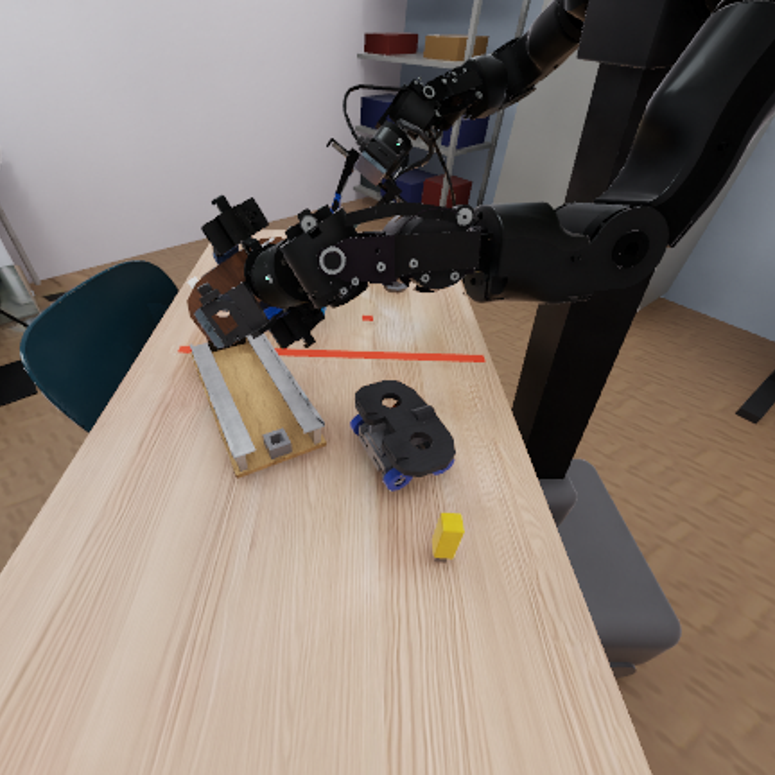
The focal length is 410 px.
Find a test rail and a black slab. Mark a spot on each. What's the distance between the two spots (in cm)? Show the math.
Test rail: pixel (257, 381), depth ≈ 62.2 cm
Black slab: pixel (408, 451), depth ≈ 45.2 cm
Offset in the image plane ≈ 21.0 cm
Depth offset = 62.2 - 45.2 = 17.0 cm
Distance = √(offset in the image plane² + depth offset²) = √(21.0² + 17.0²) = 27.0 cm
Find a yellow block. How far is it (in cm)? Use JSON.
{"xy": [445, 551], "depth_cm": 40.0}
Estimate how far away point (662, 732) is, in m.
0.909
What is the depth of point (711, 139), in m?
0.279
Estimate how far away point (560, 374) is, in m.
0.627
